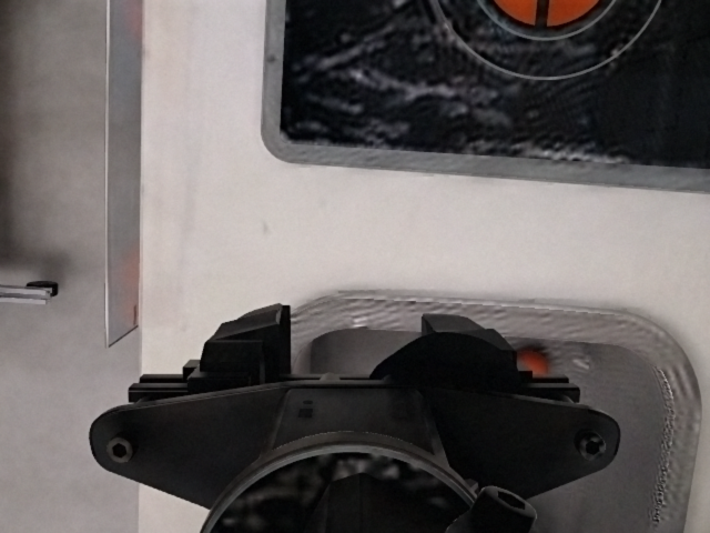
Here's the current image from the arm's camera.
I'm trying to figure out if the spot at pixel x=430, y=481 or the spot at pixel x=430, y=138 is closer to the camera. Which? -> The spot at pixel x=430, y=481.
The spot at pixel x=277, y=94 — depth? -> 236 mm.
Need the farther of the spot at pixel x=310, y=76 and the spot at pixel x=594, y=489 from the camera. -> The spot at pixel x=594, y=489.
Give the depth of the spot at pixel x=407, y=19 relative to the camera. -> 233 mm.
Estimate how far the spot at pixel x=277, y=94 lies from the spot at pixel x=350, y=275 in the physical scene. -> 75 mm.
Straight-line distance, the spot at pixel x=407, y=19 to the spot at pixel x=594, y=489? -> 239 mm.
